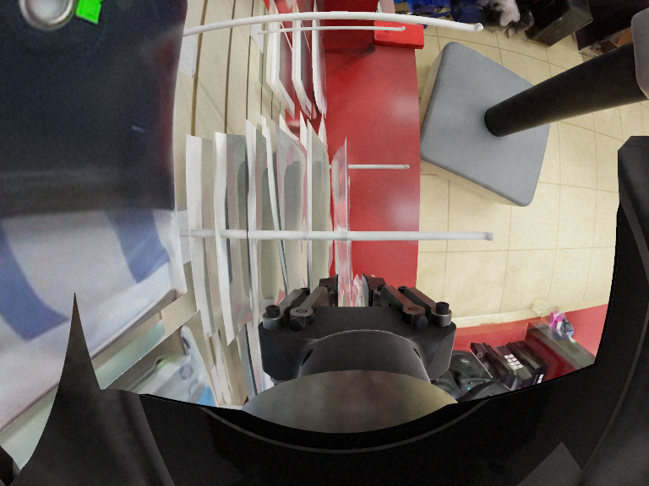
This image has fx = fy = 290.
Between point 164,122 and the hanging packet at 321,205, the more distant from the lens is the hanging packet at 321,205.
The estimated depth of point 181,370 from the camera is 130 millimeters.
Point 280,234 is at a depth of 225 millimeters.
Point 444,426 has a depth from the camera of 13 millimeters.
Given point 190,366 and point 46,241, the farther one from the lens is point 190,366.
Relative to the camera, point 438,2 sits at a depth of 967 millimeters.
